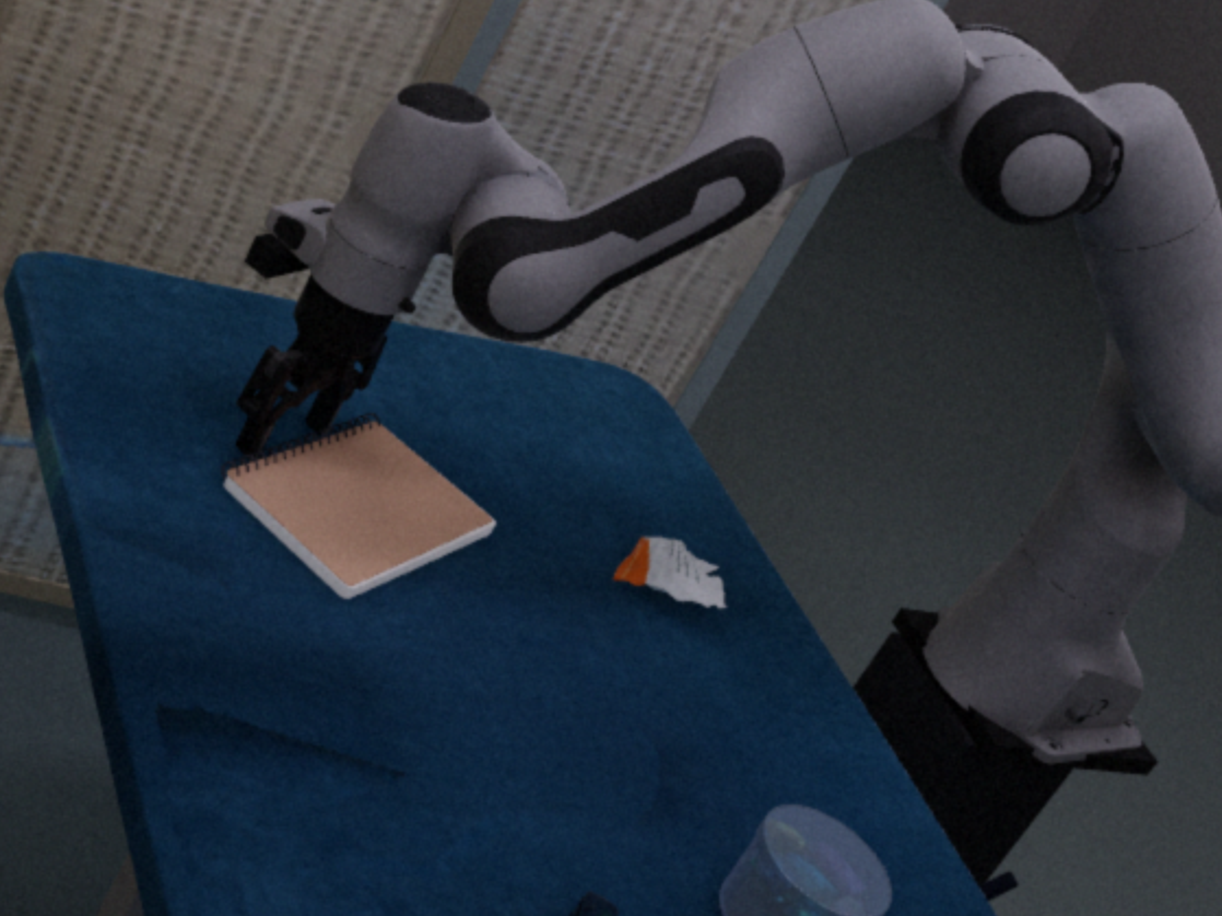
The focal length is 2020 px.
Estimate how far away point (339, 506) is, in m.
1.610
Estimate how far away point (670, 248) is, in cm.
149.2
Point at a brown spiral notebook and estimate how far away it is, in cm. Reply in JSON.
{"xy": [339, 514], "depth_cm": 160.0}
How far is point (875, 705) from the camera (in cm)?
185.5
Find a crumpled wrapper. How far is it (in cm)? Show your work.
Position in the image: (689, 571)
Edge pixels: (630, 554), (723, 584)
Span in pixels = √((723 − 630)² + (584 − 554)²) = 98 px
Physical span ≈ 8.3 cm
Depth = focal length × physical span / span in pixels = 2020 × 8.3 / 98 = 171.1 cm
